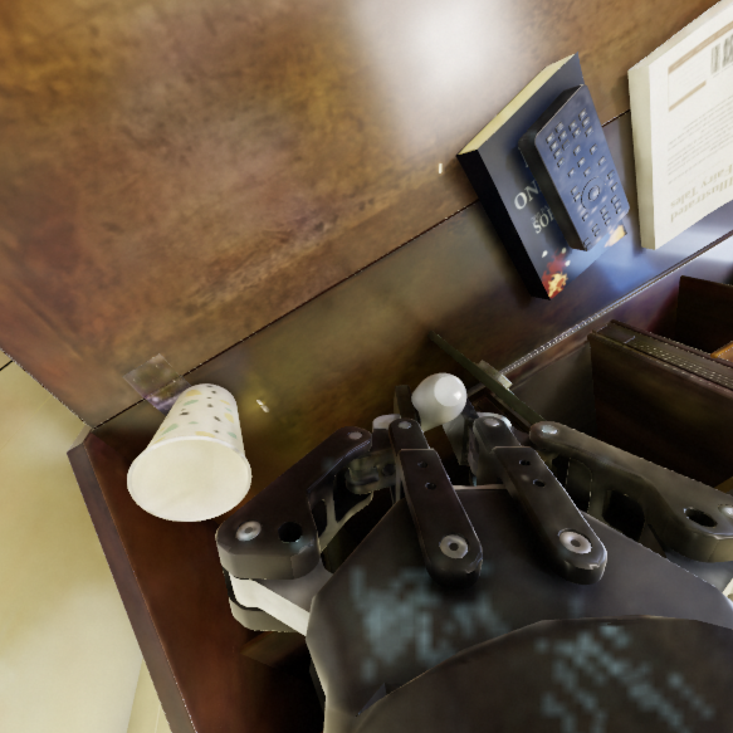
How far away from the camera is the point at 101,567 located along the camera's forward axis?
75.3 cm

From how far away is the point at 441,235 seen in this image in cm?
35.9

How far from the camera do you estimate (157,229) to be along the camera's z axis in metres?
0.299

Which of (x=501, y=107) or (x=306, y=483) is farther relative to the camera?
(x=501, y=107)

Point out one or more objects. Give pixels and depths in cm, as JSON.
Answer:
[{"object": "remote control", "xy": [578, 165], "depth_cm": 30.9}, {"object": "compartment door", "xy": [482, 375], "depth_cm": 31.0}, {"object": "white patterned paper cup", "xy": [214, 473], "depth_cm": 33.0}, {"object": "white rounded knob", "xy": [445, 396], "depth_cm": 12.1}, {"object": "thick black book", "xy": [534, 238], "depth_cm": 35.8}]

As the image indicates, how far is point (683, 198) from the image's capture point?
40.2 centimetres

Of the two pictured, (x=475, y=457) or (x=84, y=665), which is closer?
(x=475, y=457)

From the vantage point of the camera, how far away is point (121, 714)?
631 millimetres

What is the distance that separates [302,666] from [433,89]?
2.085 feet

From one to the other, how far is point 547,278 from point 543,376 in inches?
6.35

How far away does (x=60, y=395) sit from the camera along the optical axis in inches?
12.84

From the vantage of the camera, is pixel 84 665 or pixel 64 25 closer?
pixel 64 25

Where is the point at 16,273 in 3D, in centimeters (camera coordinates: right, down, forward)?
(-28.9, -7.6, 28.7)

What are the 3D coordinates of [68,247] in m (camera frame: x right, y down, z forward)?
(-0.248, -0.099, 0.289)

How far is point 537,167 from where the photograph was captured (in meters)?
0.310

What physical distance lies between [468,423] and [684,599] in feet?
0.246

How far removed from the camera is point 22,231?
0.279 meters

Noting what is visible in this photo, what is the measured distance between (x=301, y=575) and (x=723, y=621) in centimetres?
8.1
